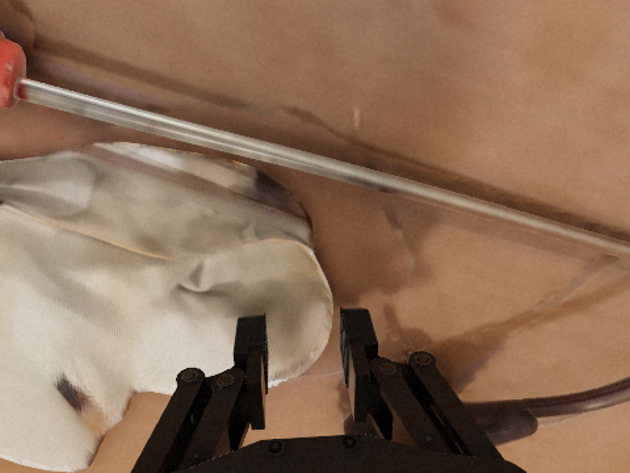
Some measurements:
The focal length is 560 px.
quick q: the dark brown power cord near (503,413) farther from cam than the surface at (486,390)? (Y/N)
N
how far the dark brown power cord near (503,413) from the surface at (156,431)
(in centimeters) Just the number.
11.1
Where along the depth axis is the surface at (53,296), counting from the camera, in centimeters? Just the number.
17.5
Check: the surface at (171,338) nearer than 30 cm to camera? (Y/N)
Y
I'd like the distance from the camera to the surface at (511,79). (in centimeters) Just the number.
15.8
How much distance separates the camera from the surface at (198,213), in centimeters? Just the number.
16.8
